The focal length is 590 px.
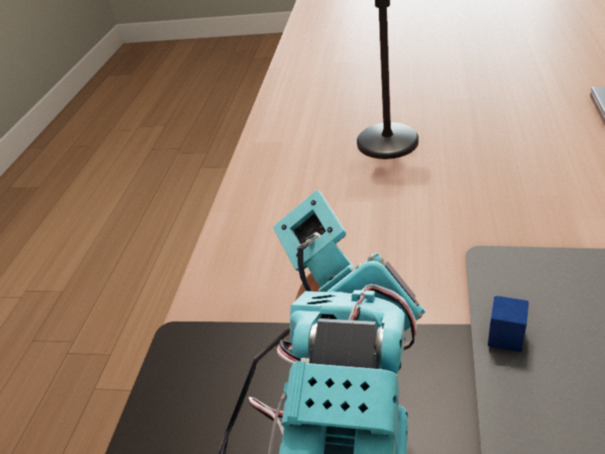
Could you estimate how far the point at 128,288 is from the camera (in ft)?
5.80

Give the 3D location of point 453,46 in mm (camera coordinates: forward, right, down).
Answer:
(1036, 263, -315)

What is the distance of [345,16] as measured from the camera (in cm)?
121.4

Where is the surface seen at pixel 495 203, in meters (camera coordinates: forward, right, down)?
(0.682, 0.222, -0.027)

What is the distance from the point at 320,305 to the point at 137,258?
163.4 cm

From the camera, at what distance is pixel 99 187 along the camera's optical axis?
223.5cm

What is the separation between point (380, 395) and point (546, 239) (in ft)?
1.39

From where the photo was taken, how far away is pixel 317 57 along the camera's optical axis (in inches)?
41.99

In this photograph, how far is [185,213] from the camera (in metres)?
2.04

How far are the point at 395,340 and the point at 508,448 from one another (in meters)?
0.22

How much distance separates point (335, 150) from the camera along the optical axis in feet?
2.67

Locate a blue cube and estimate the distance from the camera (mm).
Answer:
[506,325], 496 mm

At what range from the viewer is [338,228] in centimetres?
38.9

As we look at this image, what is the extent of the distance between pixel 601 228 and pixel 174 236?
1506mm

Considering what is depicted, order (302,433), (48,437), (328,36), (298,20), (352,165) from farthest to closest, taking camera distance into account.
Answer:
(48,437) > (298,20) > (328,36) > (352,165) > (302,433)

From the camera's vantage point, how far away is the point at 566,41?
1.00 meters

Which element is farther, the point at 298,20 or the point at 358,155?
the point at 298,20

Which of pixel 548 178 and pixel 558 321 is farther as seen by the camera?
pixel 548 178
